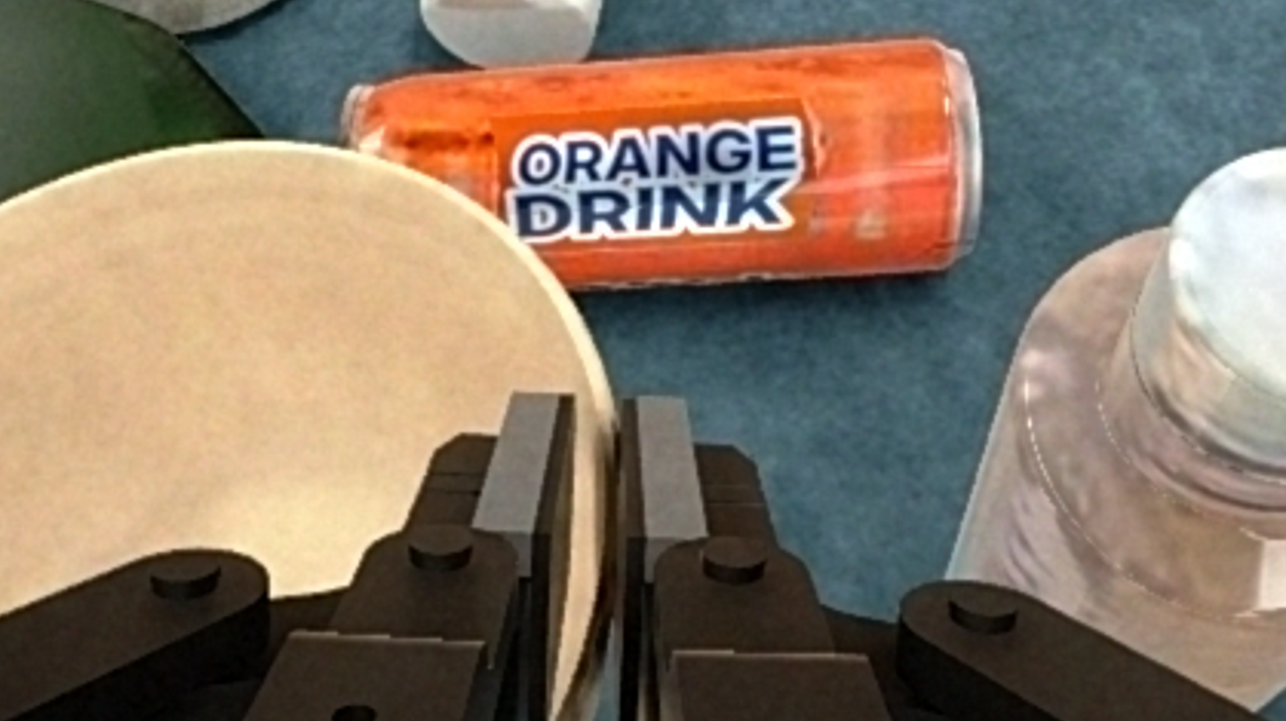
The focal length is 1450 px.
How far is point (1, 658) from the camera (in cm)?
9.5
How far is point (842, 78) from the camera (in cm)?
33.4
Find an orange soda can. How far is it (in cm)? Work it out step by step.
Location: (750, 188)
Opposite edges: (653, 58), (669, 284)
Span in pixels = sqrt((669 - 653)^2 + (284 - 58)^2) = 227 px
Actual span: about 5.4 cm
Depth = focal length * actual span / span in pixels = 1450 * 5.4 / 227 = 34.5 cm
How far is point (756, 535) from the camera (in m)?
0.130
